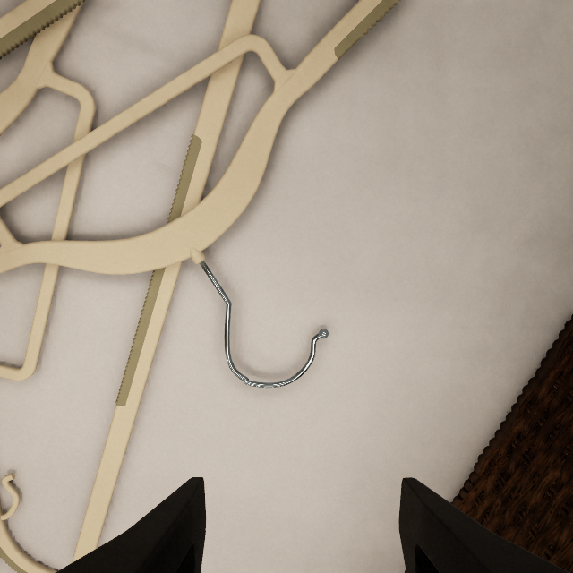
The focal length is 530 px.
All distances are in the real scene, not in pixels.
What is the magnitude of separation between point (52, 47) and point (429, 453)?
10.94 inches

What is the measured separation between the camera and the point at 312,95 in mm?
242

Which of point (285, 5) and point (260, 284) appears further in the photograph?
point (260, 284)

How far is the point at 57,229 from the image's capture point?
25.6 centimetres

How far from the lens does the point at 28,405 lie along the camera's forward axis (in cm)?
28.9

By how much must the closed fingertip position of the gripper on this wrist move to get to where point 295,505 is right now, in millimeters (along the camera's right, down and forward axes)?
(1, 77, 184)

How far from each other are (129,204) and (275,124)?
3.19 inches

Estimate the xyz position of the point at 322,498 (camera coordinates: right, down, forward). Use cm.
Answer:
(2.1, 12.2, 30.5)

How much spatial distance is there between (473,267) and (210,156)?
140 mm

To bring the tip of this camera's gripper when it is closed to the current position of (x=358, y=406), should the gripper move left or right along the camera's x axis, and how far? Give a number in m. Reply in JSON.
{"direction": "right", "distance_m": 0.036}

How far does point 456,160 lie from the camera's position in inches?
9.86

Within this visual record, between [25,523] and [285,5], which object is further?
[25,523]

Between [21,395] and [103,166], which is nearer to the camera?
[103,166]

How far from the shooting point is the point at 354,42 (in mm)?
227

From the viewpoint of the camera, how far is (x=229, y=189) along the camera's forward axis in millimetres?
245

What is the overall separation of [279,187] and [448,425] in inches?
6.29

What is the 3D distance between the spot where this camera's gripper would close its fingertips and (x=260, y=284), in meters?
0.155

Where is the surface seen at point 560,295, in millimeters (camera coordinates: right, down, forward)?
(140, 5, 269)

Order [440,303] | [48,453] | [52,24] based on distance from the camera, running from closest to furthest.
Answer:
[52,24] → [440,303] → [48,453]

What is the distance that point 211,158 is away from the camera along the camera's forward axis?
246 millimetres

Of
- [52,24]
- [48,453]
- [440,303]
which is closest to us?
[52,24]

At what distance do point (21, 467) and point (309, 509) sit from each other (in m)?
0.166

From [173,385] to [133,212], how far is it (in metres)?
0.094

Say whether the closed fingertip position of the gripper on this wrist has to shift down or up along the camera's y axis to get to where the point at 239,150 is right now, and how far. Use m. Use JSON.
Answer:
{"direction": "up", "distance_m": 0.112}

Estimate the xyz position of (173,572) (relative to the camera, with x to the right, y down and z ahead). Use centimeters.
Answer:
(-2.0, 5.0, 9.2)

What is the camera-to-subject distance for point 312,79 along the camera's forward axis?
231 mm

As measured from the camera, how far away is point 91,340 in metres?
0.278
